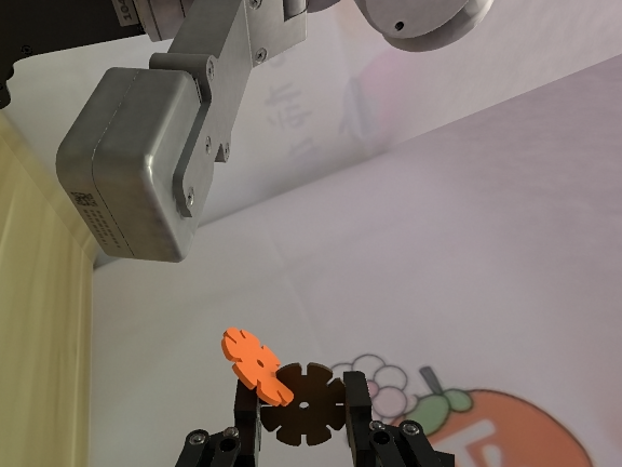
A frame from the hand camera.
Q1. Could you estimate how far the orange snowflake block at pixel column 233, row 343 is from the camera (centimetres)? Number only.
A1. 15.6

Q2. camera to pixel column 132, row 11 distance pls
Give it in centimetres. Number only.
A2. 20.2

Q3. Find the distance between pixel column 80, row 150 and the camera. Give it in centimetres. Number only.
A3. 10.5

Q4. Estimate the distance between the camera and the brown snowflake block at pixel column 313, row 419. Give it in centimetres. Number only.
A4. 16.5

